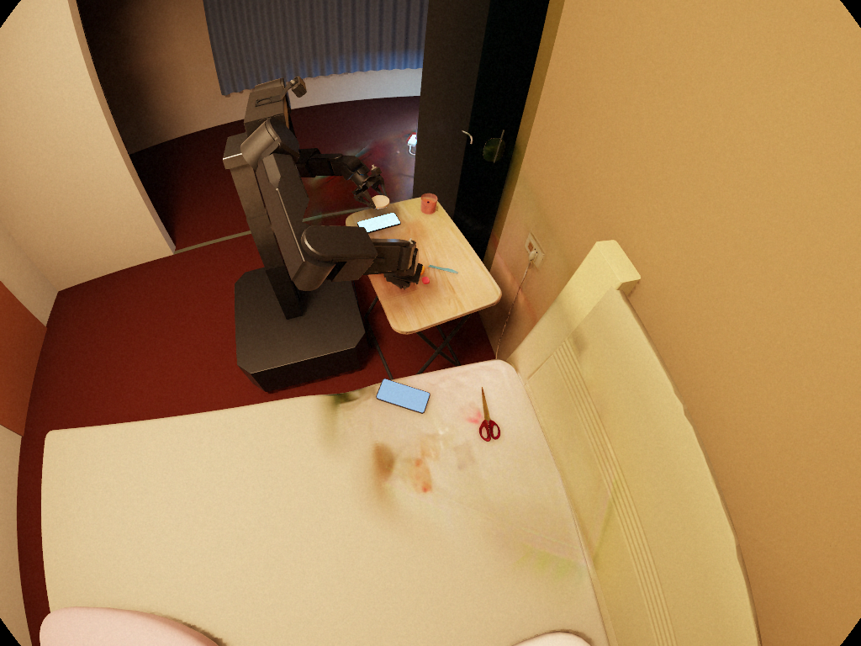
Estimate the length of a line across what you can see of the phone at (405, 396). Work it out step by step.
Physical size ~ 15.7 cm
Edges: (379, 388), (427, 403)
Size in pixels = sqrt((427 - 379)**2 + (403 - 388)**2) = 50 px
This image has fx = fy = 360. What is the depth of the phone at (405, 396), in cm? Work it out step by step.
Depth = focal length * physical size / size in pixels = 360 * 15.7 / 50 = 113.0 cm
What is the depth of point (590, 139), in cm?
81.3
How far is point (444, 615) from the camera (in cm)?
75.4
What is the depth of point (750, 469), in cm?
47.5
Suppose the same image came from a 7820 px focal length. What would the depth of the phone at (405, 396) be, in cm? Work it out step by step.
Depth = focal length * physical size / size in pixels = 7820 * 15.7 / 50 = 2455.5 cm
